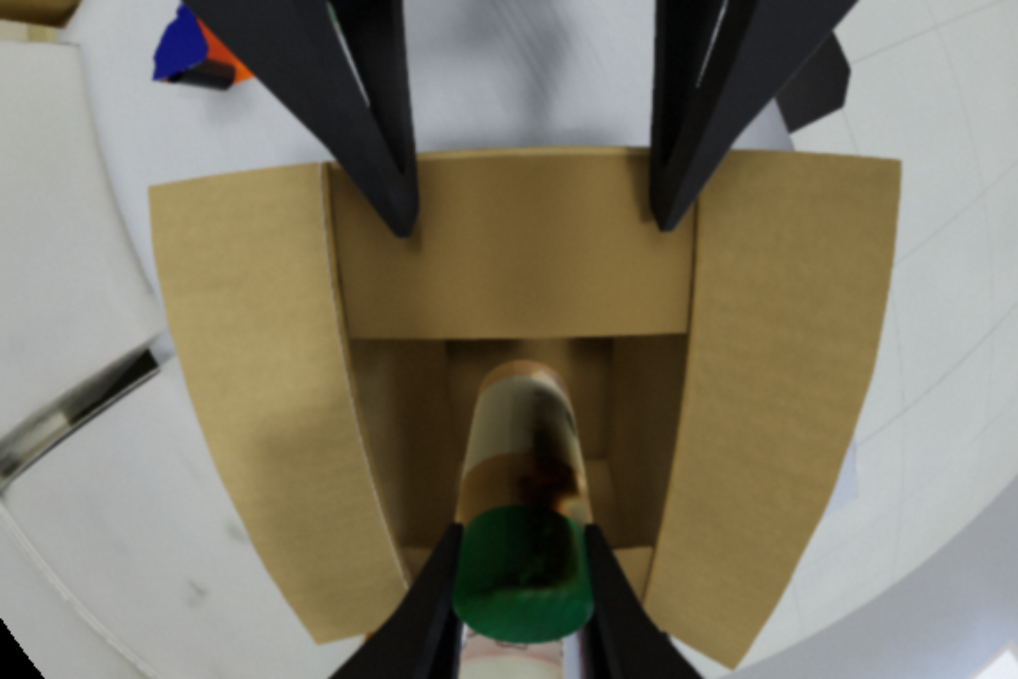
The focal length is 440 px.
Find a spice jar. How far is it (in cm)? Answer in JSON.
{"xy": [542, 466], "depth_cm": 10.6}
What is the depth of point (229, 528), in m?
0.23
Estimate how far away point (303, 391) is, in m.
0.12
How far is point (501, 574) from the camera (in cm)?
7.4
